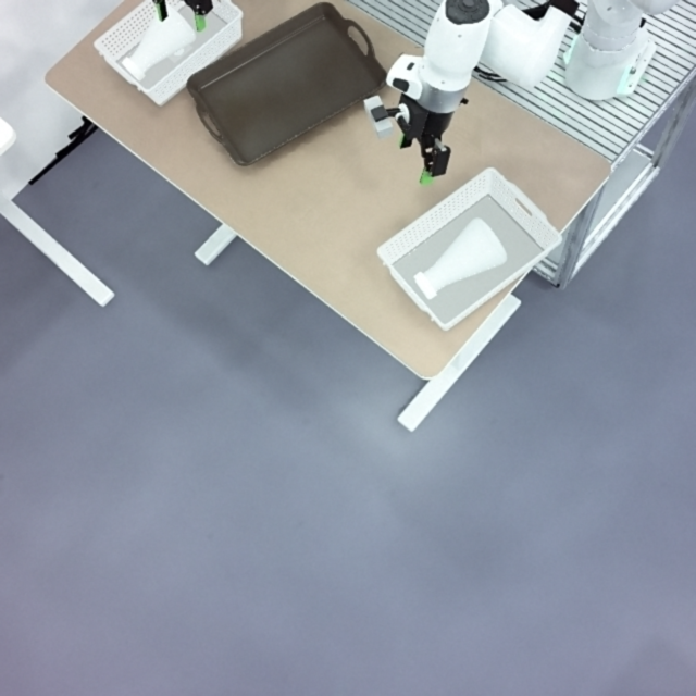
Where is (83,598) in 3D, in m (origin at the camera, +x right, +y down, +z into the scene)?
(-0.794, 0.751, 2.223)

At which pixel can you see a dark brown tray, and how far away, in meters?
[280, 96], 1.669 meters

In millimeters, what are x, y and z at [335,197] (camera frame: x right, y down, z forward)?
(-26, -319, 1568)

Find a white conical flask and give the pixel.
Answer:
[165, 34]

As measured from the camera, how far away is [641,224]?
7.857ft

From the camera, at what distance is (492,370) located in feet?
7.537

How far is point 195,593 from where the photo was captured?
2187 millimetres

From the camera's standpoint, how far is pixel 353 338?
2389mm

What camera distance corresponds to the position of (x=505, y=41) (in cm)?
116.5

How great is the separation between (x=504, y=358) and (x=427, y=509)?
523 mm

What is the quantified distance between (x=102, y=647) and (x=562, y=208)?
1766 mm

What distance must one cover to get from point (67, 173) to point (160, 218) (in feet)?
1.414

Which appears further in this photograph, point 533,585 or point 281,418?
point 281,418

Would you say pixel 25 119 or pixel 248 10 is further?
pixel 25 119

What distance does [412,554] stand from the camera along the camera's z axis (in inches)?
84.50

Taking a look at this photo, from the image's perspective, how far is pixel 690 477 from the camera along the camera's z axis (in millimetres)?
2120

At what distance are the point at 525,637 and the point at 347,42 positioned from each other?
1.607m

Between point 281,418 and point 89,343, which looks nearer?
point 281,418

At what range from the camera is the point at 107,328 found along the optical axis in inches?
98.96
